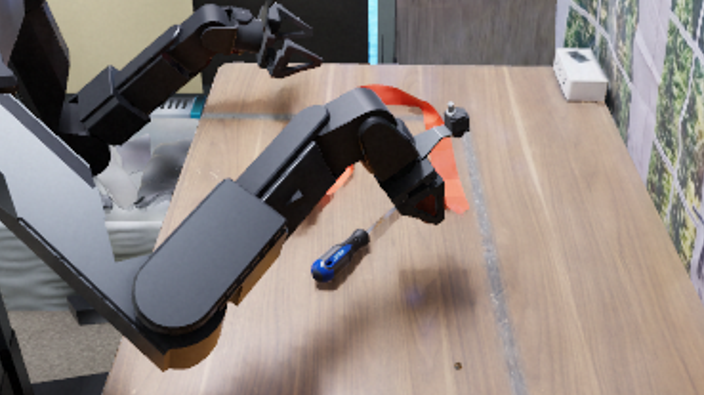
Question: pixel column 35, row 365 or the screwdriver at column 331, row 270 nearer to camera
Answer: The screwdriver at column 331, row 270.

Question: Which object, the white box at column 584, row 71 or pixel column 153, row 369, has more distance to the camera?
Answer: The white box at column 584, row 71.

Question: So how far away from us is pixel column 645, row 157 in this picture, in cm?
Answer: 133 cm.

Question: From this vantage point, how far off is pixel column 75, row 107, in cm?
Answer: 150 cm.

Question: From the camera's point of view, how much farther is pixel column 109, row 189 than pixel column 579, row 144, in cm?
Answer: 91 cm.

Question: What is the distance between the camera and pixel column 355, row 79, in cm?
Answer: 163 cm.

